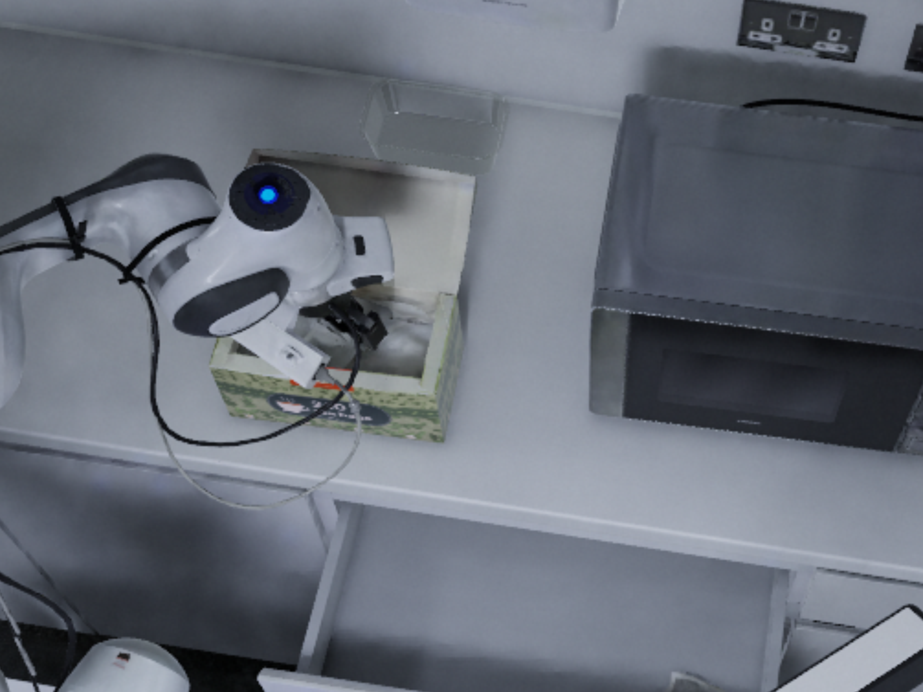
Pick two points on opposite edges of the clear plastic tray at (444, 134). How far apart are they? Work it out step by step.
True span ~ 18.0 cm
Edges: (363, 113), (504, 136)
Span in the image = sqrt((504 - 363)**2 + (136 - 113)**2) = 143 px
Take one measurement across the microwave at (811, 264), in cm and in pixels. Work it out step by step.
True span ~ 36.6 cm
Edges: (789, 440), (830, 117)
Span in the image = sqrt((830 - 789)**2 + (440 - 117)**2) = 326 px
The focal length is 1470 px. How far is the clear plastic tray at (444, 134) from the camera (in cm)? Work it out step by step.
Distance = focal length * true span / span in the image = 1470 * 18.0 / 143 = 185.0 cm
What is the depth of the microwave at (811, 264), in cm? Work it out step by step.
Distance = focal length * true span / span in the image = 1470 * 36.6 / 326 = 165.0 cm
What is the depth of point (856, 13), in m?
1.714
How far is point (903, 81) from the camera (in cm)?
180.7
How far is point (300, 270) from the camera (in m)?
1.375
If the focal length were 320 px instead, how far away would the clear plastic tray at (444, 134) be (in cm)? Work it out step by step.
Distance = focal length * true span / span in the image = 320 * 18.0 / 143 = 40.3 cm
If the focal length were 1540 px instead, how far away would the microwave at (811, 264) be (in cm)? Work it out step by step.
Distance = focal length * true span / span in the image = 1540 * 36.6 / 326 = 172.9 cm
